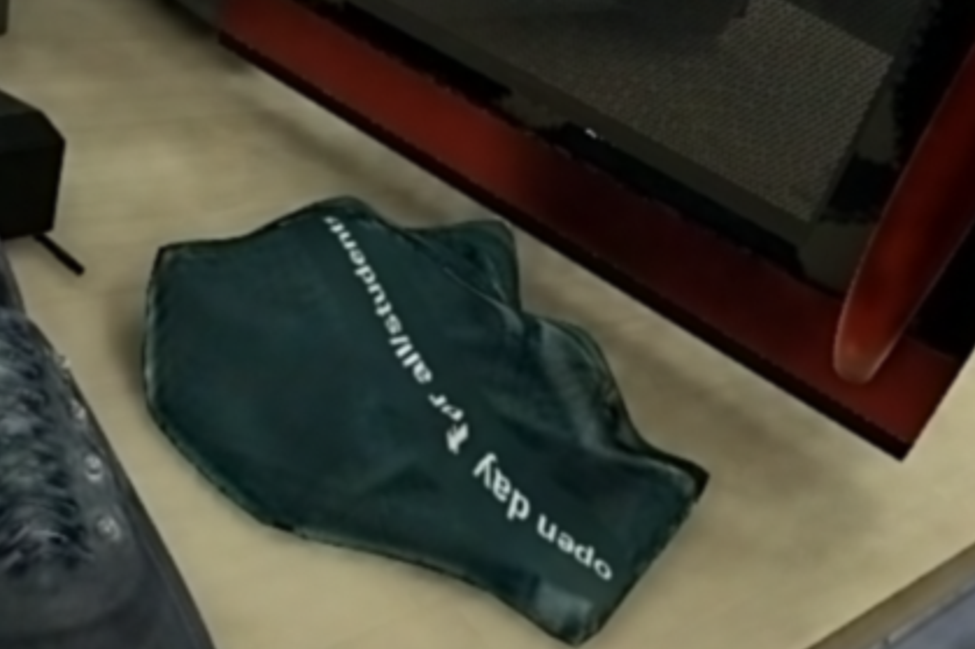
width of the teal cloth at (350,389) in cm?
Looks like 20.8 centimetres.
